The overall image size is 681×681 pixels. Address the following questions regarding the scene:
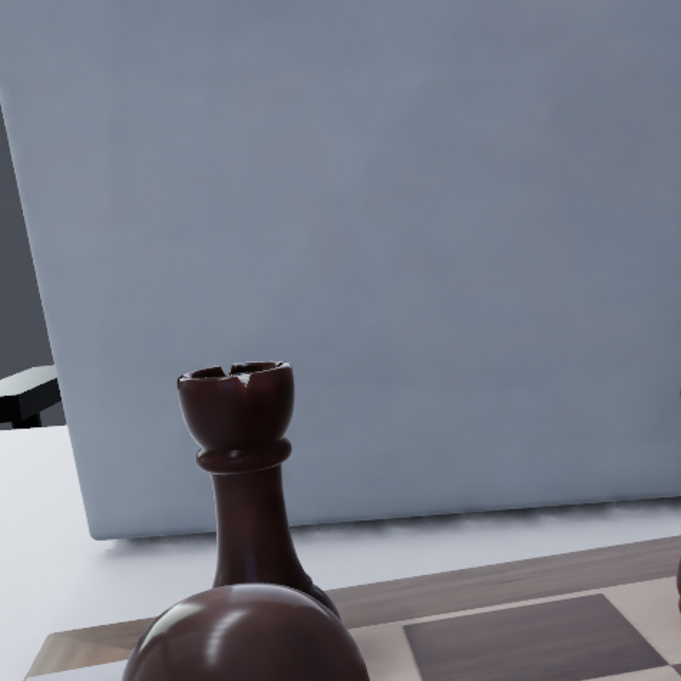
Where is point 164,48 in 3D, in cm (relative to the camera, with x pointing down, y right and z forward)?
(-7.7, -4.5, 31.6)

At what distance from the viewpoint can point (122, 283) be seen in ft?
1.098

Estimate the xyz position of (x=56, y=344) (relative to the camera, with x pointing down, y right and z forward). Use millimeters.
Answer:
(1, -79, 343)

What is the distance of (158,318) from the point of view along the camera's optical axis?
0.335 meters

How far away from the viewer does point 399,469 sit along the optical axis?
0.333 m

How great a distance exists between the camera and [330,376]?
1.082 feet

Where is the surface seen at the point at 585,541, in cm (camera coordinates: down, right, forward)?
(5.3, 6.5, 30.5)

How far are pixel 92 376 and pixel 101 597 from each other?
6.4 centimetres

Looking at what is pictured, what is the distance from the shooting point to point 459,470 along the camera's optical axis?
33.0 cm

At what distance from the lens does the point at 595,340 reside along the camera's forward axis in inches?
12.32

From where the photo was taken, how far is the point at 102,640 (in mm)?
240

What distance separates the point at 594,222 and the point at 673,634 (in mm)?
134

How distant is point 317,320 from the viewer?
0.327 metres

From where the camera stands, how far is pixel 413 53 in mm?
304
